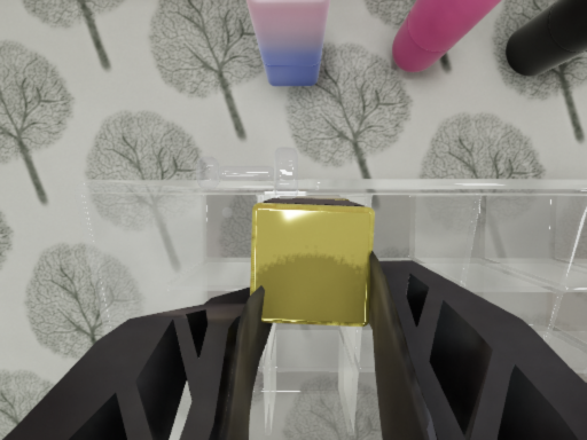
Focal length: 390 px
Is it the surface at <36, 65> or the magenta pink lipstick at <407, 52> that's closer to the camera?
The closer one is the magenta pink lipstick at <407, 52>.

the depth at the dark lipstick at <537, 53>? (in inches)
About 5.6 inches from the camera.

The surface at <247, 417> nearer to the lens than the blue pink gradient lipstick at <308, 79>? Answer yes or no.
yes

